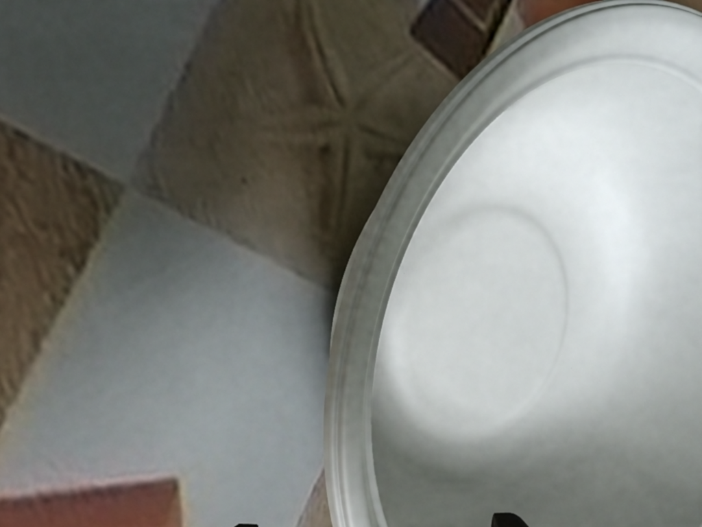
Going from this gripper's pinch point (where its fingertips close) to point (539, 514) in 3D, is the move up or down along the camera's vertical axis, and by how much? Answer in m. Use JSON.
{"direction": "down", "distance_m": 0.023}

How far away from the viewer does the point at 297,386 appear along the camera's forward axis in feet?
0.573

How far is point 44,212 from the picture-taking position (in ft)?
0.465

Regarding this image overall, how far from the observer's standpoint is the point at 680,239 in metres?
0.208

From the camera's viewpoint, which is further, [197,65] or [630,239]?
[630,239]

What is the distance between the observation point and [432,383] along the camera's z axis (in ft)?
0.623

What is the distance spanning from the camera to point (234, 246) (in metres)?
0.162

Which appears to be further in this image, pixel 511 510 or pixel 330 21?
pixel 511 510

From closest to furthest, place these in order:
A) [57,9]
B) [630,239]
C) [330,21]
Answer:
[57,9] → [330,21] → [630,239]

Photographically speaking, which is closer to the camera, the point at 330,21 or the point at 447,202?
the point at 330,21

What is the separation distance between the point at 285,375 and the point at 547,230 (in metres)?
0.075

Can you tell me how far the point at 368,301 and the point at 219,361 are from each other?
0.050 metres

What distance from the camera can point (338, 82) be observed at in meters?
0.169

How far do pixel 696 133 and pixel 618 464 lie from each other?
8.4cm

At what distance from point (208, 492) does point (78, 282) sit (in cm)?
5.1

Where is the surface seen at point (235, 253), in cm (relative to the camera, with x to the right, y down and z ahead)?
(-2.2, -0.2, 16.2)

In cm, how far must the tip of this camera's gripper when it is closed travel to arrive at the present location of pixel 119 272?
7.1

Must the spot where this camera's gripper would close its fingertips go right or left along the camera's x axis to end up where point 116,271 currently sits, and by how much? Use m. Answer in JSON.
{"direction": "left", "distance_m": 0.045}

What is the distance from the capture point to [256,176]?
162 mm

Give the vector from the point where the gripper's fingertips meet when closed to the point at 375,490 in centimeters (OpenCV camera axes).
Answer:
(0.1, -0.1, 2.9)

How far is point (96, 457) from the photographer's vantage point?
15.4 cm

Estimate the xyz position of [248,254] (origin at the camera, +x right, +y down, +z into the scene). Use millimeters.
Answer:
(-20, -2, 164)

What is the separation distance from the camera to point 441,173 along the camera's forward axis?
0.136 metres

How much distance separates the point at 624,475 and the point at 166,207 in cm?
13.2

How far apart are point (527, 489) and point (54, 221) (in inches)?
5.14

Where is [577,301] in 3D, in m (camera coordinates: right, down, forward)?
(0.058, 0.010, 0.215)

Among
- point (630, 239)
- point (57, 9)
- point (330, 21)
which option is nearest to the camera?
point (57, 9)
